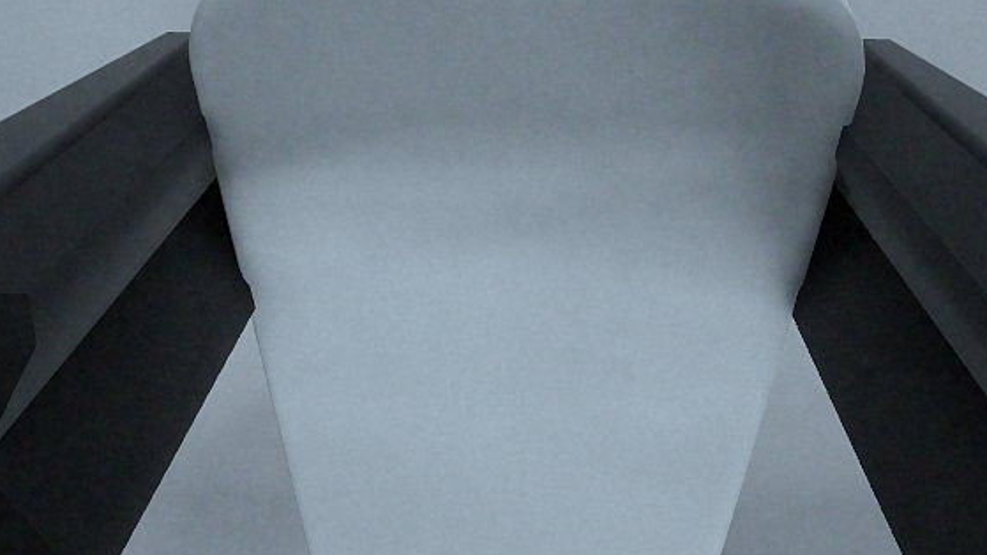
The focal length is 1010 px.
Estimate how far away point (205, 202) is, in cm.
9.2
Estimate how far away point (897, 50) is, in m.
0.097
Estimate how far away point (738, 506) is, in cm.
25.2
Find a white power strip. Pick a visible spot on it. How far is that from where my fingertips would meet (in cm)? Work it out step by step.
Where the fingertips would meet: pixel (527, 134), depth: about 10.9 cm
White power strip: pixel (442, 174), depth: about 8.3 cm
Ahead = object depth - fingertip depth = 8.3 - 10.9 = -2.6 cm
Right of the fingertips: about -0.7 cm
Down from the fingertips: about 0.3 cm
Total distance = sqrt(ahead^2 + right^2 + down^2) = sqrt((-2.6)^2 + (-0.7)^2 + 0.3^2) = 2.7 cm
